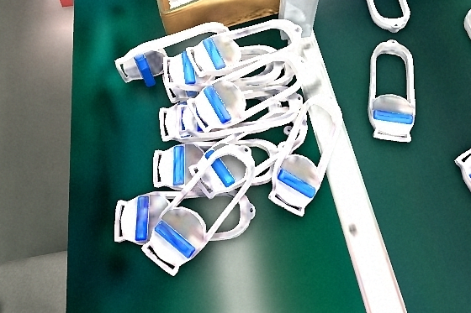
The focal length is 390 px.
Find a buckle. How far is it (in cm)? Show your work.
Pixel: (184, 239)
Endpoints: (182, 188), (222, 222)
Span in the image = sqrt((222 - 182)^2 + (222 - 188)^2) = 52 px
Real span: about 5.6 cm
Distance = focal length * real span / span in the image = 390 * 5.6 / 52 = 42.0 cm
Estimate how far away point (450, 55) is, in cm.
54.9
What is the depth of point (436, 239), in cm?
43.1
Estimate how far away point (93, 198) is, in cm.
44.9
